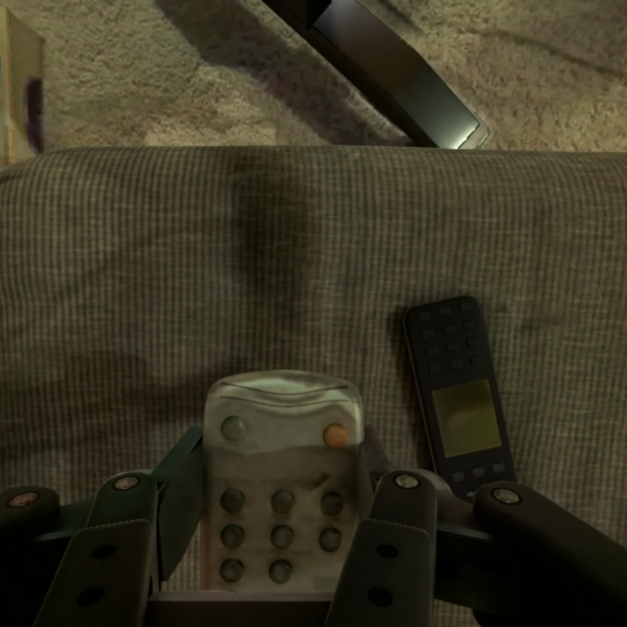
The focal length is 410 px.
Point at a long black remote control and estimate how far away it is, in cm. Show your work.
Pixel: (458, 429)
Edges: (421, 408), (499, 391)
Span in pixels = √((499 − 421)² + (408 − 391)²) = 80 px
Actual span ≈ 5.3 cm
Depth = focal length × actual span / span in pixels = 410 × 5.3 / 80 = 27.2 cm
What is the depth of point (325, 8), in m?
0.560
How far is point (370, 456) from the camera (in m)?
0.107
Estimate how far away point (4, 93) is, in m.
0.603
